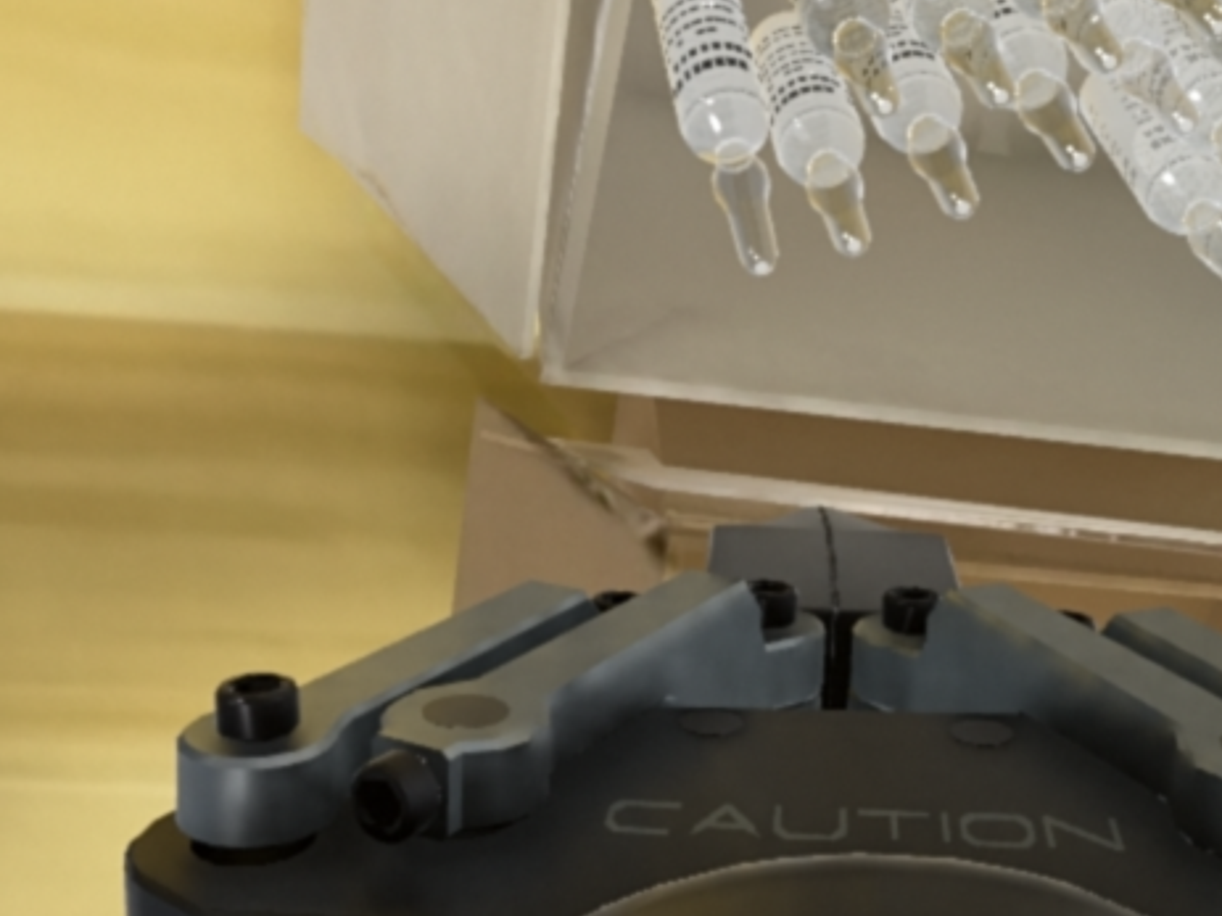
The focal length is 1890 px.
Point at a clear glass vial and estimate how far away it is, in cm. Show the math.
Pixel: (716, 104)
Edges: (678, 121), (767, 97)
Size in pixels = √((767 - 678)² + (121 - 97)²) = 92 px
True size ≈ 1.8 cm
Depth = focal length · true size / size in pixels = 1890 · 1.8 / 92 = 37.0 cm
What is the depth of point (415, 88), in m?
0.33
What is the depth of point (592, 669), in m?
0.13
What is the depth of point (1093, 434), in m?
0.33
